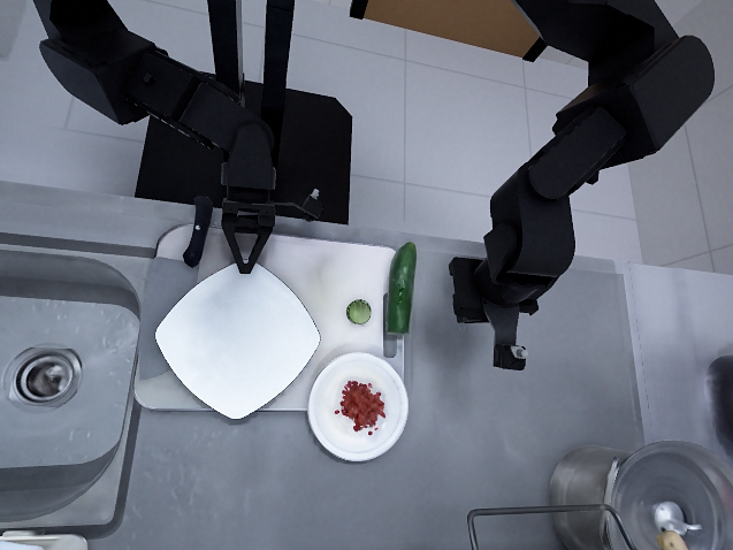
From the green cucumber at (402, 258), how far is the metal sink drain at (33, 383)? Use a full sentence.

In the real scene, the green cucumber at (402, 258) and the metal sink drain at (33, 383) are separated by 67.5 centimeters, point to point.

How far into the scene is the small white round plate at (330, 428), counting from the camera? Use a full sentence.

The z-distance from the camera to the small white round plate at (330, 428) is 60.7 centimeters.

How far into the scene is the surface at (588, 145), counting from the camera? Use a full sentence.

In camera coordinates, the surface at (588, 145) has a depth of 44.1 centimeters.

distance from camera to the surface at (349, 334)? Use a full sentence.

The surface at (349, 334) sits 66.1 centimeters from the camera.

